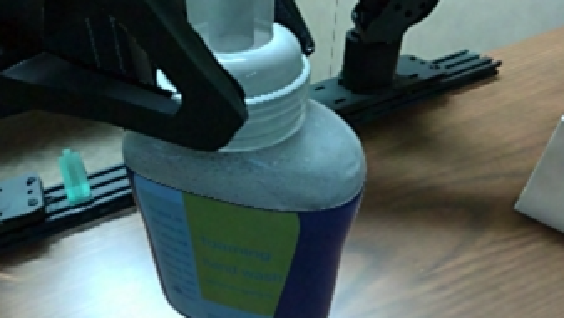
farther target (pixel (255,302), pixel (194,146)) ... pixel (255,302)
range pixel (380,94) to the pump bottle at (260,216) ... 0.42 m
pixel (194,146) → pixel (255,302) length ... 0.07 m
